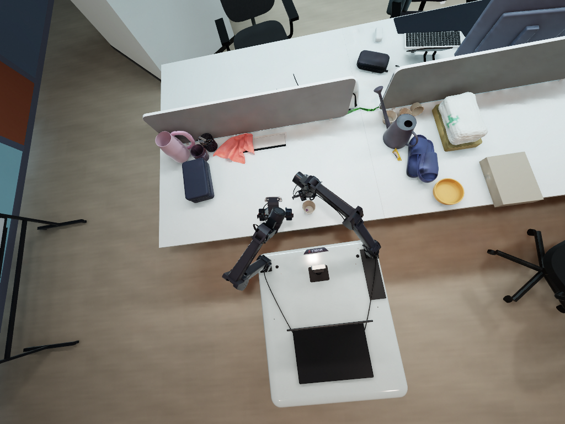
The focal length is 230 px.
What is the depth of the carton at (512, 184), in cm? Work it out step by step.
Real size ≈ 28.7 cm
Opposite edges: (502, 154), (519, 204)
Size in the image = √((519 - 502)² + (204 - 154)²) = 53 px
Depth = focal length × real size / size in the image = 230 × 28.7 / 53 = 124.5 cm
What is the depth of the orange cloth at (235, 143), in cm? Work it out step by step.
Real size ≈ 17.6 cm
Opposite edges: (232, 160), (238, 135)
Size in the image = √((238 - 232)² + (160 - 135)²) = 26 px
Depth = focal length × real size / size in the image = 230 × 17.6 / 26 = 155.7 cm
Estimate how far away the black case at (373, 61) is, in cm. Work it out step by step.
Real size ≈ 19.6 cm
Opposite edges: (358, 58), (387, 64)
Size in the image = √((387 - 358)² + (64 - 58)²) = 30 px
Depth = focal length × real size / size in the image = 230 × 19.6 / 30 = 150.3 cm
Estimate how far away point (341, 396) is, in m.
1.17
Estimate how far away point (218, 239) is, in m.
1.43
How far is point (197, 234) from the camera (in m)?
1.45
